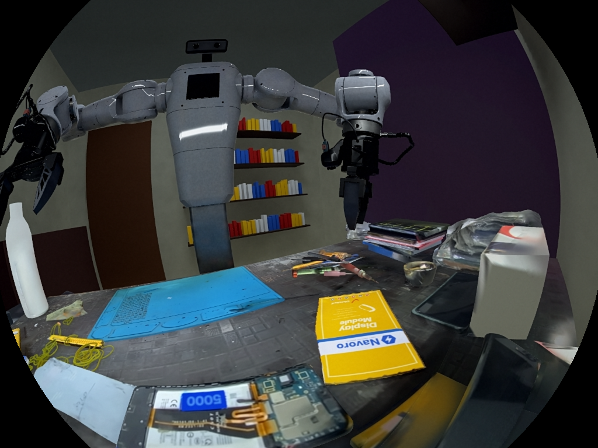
Seen from the camera, of the blue work mat at 216,293 and the black phone at 490,358 the further one is the blue work mat.
Depth comparison of pixel 364,319 and the yellow pack at 350,342: the farther is pixel 364,319.
The z-distance from the camera to the light grey sheet at 127,387 is 0.11 meters.
